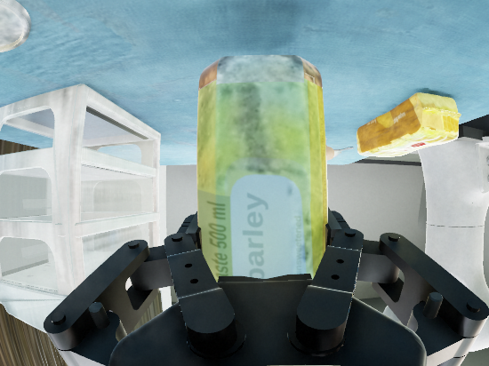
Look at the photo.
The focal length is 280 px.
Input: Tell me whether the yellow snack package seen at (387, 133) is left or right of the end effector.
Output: right
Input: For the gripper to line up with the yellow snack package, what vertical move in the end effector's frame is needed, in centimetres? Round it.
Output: up 3 cm
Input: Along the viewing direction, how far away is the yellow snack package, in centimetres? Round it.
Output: 30 cm
